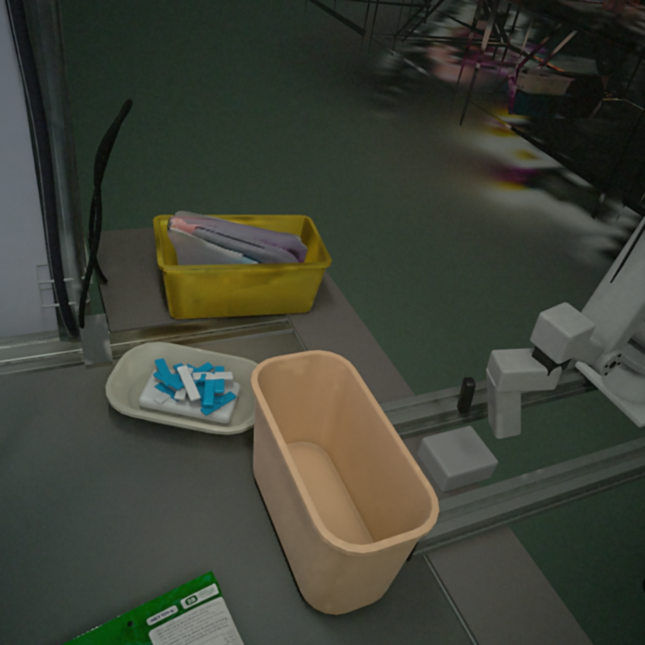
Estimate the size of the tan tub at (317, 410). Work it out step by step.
Physical span: about 20.2 cm
Edge pixels: (292, 354), (386, 589)
Span in the image = sqrt((386 - 292)^2 + (589 - 354)^2) = 253 px
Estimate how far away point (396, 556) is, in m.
0.42
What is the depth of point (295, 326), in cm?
73.4
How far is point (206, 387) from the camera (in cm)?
58.5
